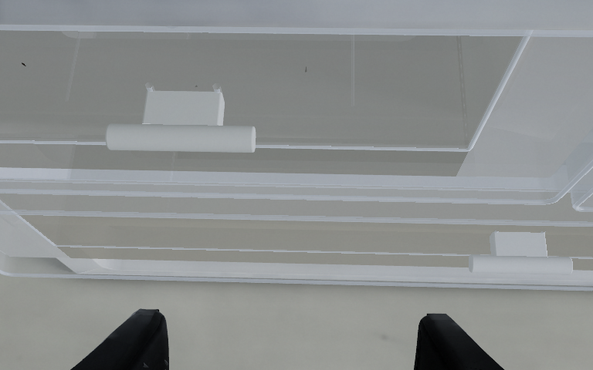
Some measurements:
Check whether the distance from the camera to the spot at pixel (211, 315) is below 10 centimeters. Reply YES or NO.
NO
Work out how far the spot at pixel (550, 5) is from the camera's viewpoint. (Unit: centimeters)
Estimated at 8.7 centimeters.
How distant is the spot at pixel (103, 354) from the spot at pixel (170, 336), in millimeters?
I'd say 200 millimeters.
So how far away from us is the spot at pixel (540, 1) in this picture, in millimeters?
86 millimeters or so.
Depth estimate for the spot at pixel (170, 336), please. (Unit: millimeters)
Around 292 millimeters.
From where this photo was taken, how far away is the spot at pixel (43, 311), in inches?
11.7 inches from the camera.
